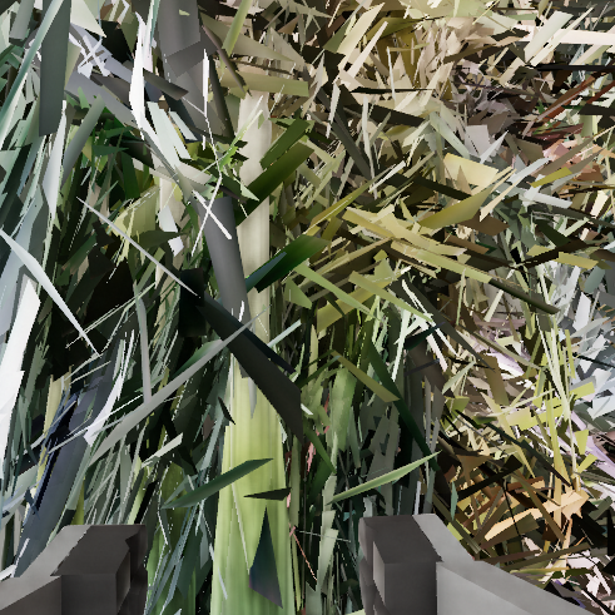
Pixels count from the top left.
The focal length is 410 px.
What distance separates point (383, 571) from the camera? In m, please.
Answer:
The camera is 0.068 metres from point (383, 571).
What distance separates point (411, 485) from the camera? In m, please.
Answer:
The camera is 0.273 metres from point (411, 485).
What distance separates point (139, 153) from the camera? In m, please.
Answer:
The camera is 0.214 metres from point (139, 153).
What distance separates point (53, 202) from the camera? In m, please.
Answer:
The camera is 0.128 metres from point (53, 202).
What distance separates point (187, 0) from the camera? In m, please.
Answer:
The camera is 0.191 metres from point (187, 0).
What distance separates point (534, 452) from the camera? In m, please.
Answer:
The camera is 0.266 metres from point (534, 452).
